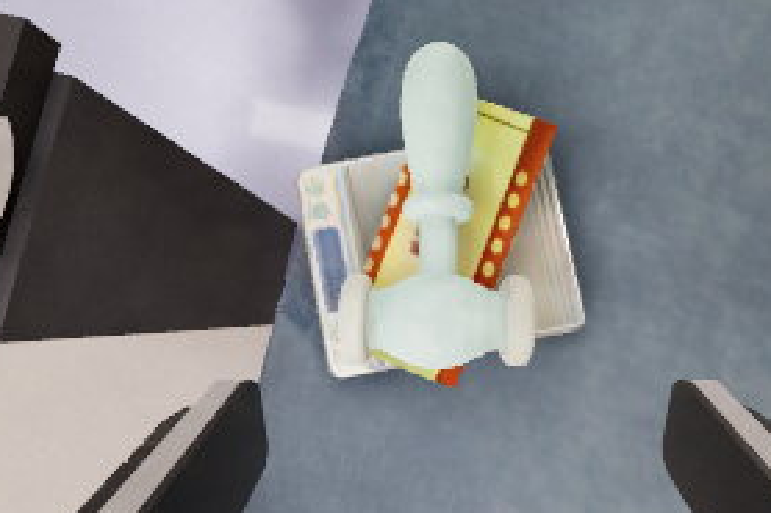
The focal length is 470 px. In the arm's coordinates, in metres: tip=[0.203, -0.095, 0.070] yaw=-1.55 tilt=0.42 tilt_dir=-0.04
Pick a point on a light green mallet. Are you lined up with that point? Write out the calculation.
Light green mallet: pixel (431, 317)
Where the gripper would land: (454, 366)
Offset right in the picture ≈ -0.008 m
Offset up in the picture ≈ 0.018 m
Picture right, in the arm's axes = (cos(yaw), sin(yaw)) = (cos(-1.55), sin(-1.55)) = (0.021, -1.000)
Picture up, in the arm's axes = (-sin(yaw), cos(yaw)) = (1.000, 0.021)
Move = offset right × picture right + offset up × picture up = -0.008 × (0.021, -1.000) + 0.018 × (1.000, 0.021) = (0.018, 0.008) m
New position = tip + move = (0.203, -0.095) + (0.018, 0.008) = (0.221, -0.087) m
Distance to move = √(0.018² + 0.008²) = 0.01970 m
Lined up (within 0.02 m)? 0.01970 < 0.02, so yes
